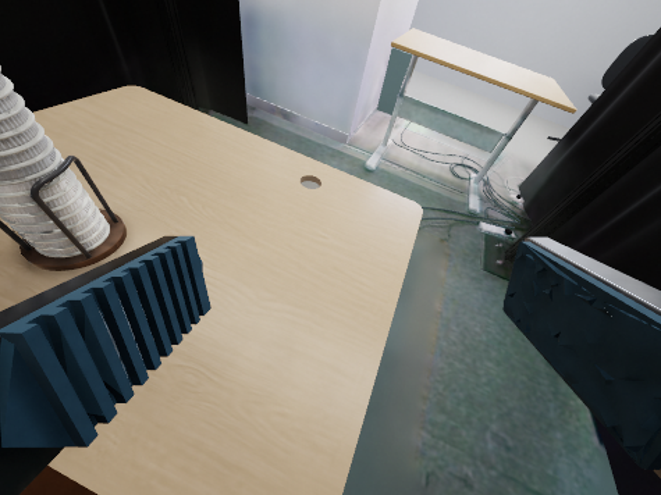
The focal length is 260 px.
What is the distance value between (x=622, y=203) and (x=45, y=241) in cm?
189.9

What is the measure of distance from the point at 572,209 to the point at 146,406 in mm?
1526

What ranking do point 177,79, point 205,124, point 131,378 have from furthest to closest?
1. point 177,79
2. point 205,124
3. point 131,378

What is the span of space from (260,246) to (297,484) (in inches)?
12.15

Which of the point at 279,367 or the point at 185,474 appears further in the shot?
the point at 279,367

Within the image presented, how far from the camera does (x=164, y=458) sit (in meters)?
0.267

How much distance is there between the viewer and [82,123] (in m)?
0.569

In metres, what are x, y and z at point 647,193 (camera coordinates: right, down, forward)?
(1.376, -0.233, 1.011)

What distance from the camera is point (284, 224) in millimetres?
483

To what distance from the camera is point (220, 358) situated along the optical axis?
1.080ft

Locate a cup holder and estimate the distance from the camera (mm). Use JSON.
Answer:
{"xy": [39, 259], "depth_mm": 362}

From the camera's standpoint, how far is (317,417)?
30.3 centimetres

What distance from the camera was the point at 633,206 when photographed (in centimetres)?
104.0

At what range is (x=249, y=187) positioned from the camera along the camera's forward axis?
0.531 meters

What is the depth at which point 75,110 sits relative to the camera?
0.592 metres

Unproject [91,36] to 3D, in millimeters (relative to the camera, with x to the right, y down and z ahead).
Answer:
(-1103, -989, 1287)

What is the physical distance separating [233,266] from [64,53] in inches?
62.01
